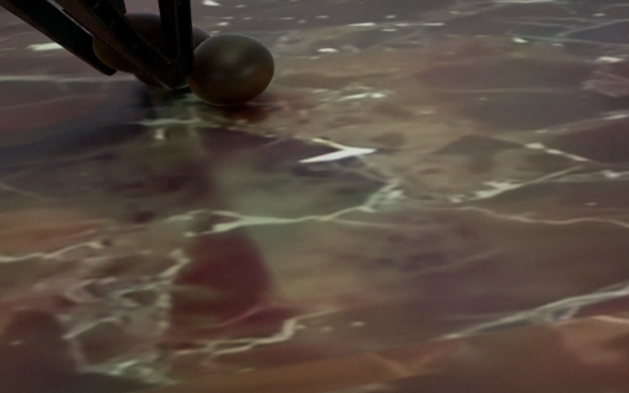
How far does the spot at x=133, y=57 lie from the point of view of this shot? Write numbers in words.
fifty-nine centimetres
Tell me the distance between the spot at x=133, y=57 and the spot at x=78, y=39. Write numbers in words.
four centimetres
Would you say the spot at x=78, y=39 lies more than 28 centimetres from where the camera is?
yep
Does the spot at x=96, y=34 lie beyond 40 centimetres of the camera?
yep
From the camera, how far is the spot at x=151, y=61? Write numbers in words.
sixty centimetres
